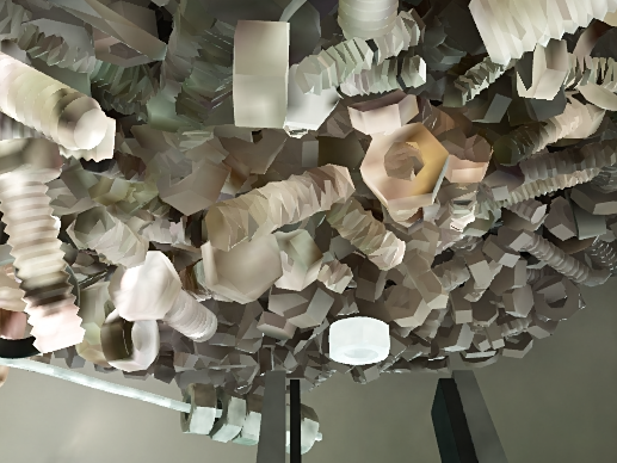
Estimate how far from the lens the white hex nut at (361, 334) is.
13.0 centimetres

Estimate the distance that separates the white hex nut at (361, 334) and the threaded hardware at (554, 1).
8.0 centimetres

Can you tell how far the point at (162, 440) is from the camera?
23.9 centimetres

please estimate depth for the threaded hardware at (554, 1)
6.9 centimetres

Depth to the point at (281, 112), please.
7.6 centimetres

